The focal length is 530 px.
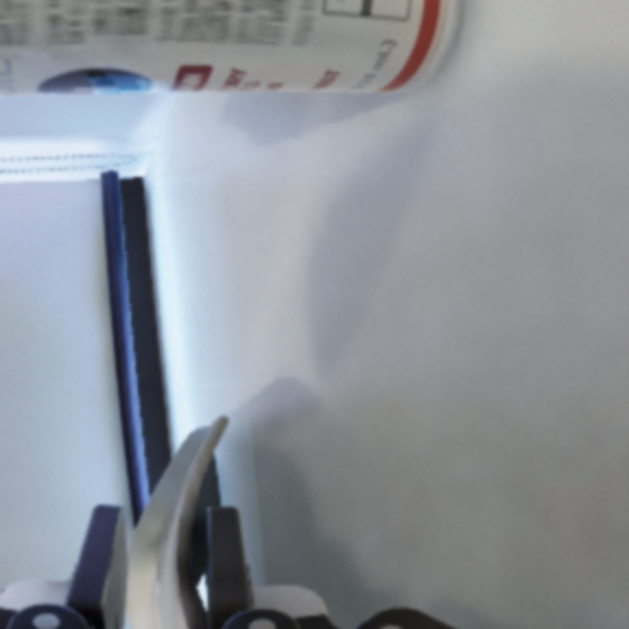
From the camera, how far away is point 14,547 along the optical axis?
372 millimetres

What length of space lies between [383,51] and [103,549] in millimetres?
105

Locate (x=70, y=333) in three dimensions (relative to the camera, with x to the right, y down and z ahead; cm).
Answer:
(-18.9, 2.1, 39.5)

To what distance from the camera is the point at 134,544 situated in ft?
0.59

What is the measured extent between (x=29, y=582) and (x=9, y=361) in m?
0.34

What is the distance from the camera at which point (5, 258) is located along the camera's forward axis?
370 mm

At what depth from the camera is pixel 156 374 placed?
1.685 ft

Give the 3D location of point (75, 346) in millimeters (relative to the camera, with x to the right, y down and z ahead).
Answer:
(-186, 32, 396)

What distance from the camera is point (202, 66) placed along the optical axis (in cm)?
7.6

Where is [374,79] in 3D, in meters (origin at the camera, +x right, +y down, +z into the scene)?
(0.013, -0.043, 0.093)

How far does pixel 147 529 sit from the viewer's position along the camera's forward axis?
0.18 m

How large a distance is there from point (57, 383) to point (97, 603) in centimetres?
35.3

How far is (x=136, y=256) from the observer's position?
50.7 cm

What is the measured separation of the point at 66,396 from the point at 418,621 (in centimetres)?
38.0

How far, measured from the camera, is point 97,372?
1.327 feet

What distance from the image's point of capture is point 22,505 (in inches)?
14.81
